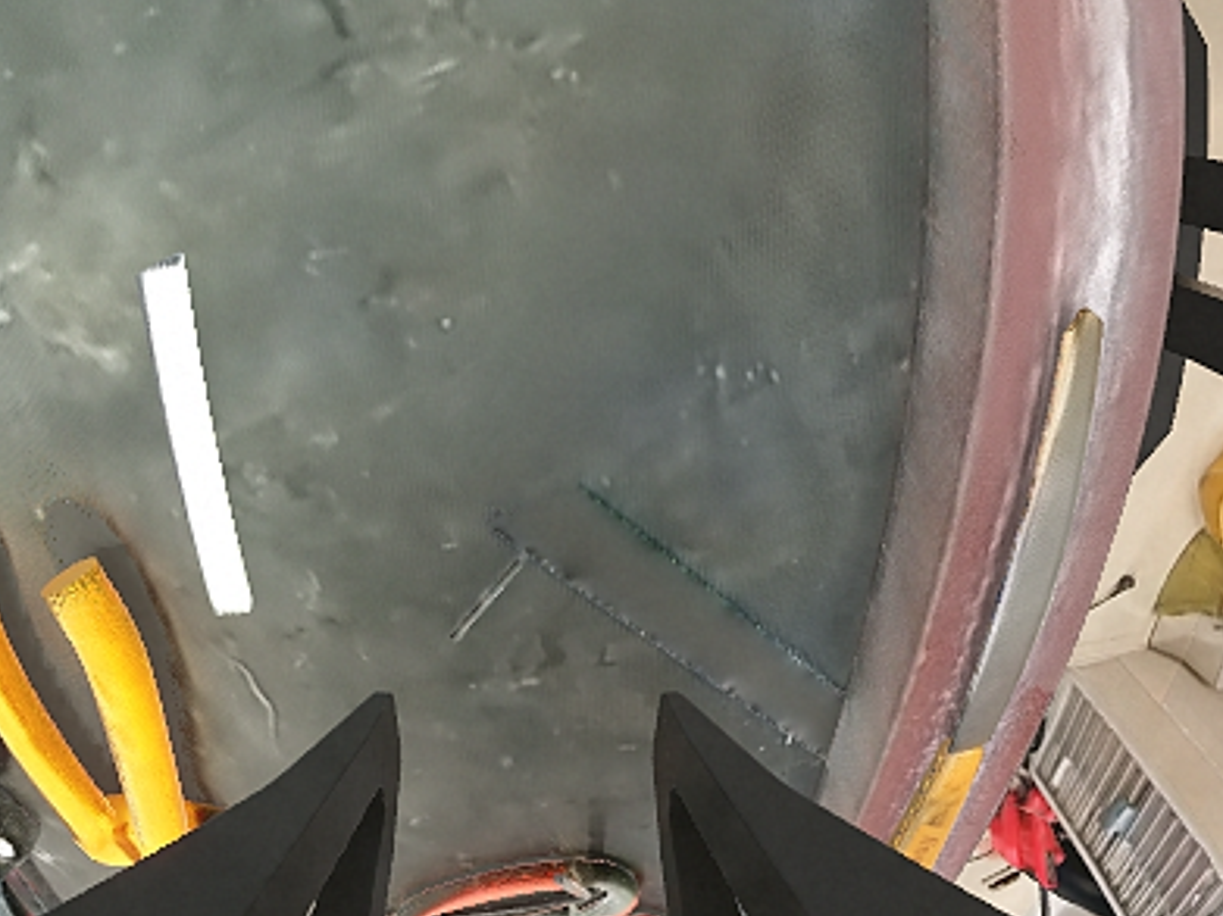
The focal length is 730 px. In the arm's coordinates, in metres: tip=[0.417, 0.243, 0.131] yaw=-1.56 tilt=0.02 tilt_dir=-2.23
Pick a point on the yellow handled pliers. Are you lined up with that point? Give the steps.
Yellow handled pliers: pixel (111, 658)
Where the gripper would land: (523, 544)
Gap right in the image ≈ -0.094 m
Gap up in the image ≈ -0.019 m
Image right, in the arm's axes = (cos(yaw), sin(yaw)) = (cos(-1.56), sin(-1.56)) = (0.011, -1.000)
Image up, in the arm's axes = (-sin(yaw), cos(yaw)) = (1.000, 0.011)
Move = gap right · image right + gap up · image up = -0.094 · (0.011, -1.000) + (-0.019) · (1.000, 0.011) = (-0.020, 0.094) m
New position = tip + move = (0.417, 0.243) + (-0.020, 0.094) = (0.397, 0.337) m
Distance to move = √((-0.020)² + 0.094²) = 0.096 m
Lined up (within 0.02 m)? 0.096 ≥ 0.02, so no
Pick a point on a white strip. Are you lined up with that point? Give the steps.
White strip: pixel (226, 583)
Where the gripper would land: (523, 544)
Gap right in the image ≈ -0.068 m
Gap up in the image ≈ -0.009 m
Image right, in the arm's axes = (cos(yaw), sin(yaw)) = (cos(-1.56), sin(-1.56)) = (0.011, -1.000)
Image up, in the arm's axes = (-sin(yaw), cos(yaw)) = (1.000, 0.011)
Move = gap right · image right + gap up · image up = -0.068 · (0.011, -1.000) + (-0.009) · (1.000, 0.011) = (-0.010, 0.068) m
New position = tip + move = (0.417, 0.243) + (-0.010, 0.068) = (0.407, 0.311) m
Distance to move = √((-0.010)² + 0.068²) = 0.069 m
Lined up (within 0.02 m)? 0.069 ≥ 0.02, so no
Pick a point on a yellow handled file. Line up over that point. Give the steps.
Yellow handled file: pixel (946, 786)
Where the gripper would land: (523, 544)
Gap right in the image ≈ 0.106 m
Gap up in the image ≈ -0.054 m
Image right, in the arm's axes = (cos(yaw), sin(yaw)) = (cos(-1.56), sin(-1.56)) = (0.011, -1.000)
Image up, in the arm's axes = (-sin(yaw), cos(yaw)) = (1.000, 0.011)
Move = gap right · image right + gap up · image up = 0.106 · (0.011, -1.000) + (-0.054) · (1.000, 0.011) = (-0.053, -0.107) m
New position = tip + move = (0.417, 0.243) + (-0.053, -0.107) = (0.364, 0.136) m
Distance to move = √((-0.053)² + (-0.107)²) = 0.119 m
Lined up to begin with (within 0.02 m)? 0.119 ≥ 0.02, so no
